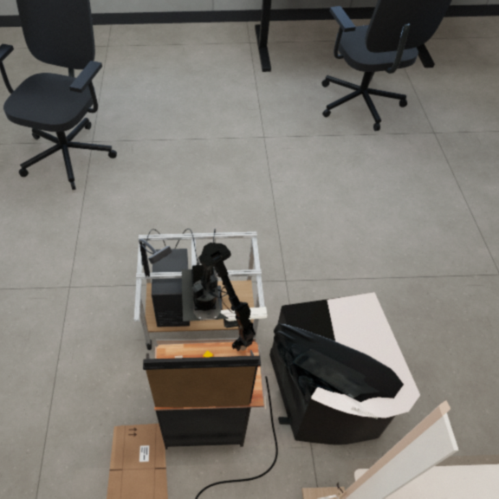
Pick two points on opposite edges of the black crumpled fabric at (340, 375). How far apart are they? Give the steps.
Real size ≈ 49.2 cm
Edge pixels: (277, 352), (394, 396)
Size in pixels = √((394 - 277)² + (396 - 352)²) = 125 px
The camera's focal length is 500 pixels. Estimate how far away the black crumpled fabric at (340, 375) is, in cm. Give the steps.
Distance = focal length × real size / size in pixels = 500 × 49.2 / 125 = 196.8 cm
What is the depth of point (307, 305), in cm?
209.7
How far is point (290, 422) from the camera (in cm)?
226.6
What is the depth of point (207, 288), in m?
1.924
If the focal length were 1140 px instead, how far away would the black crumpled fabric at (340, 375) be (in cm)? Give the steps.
Distance = focal length × real size / size in pixels = 1140 × 49.2 / 125 = 448.7 cm
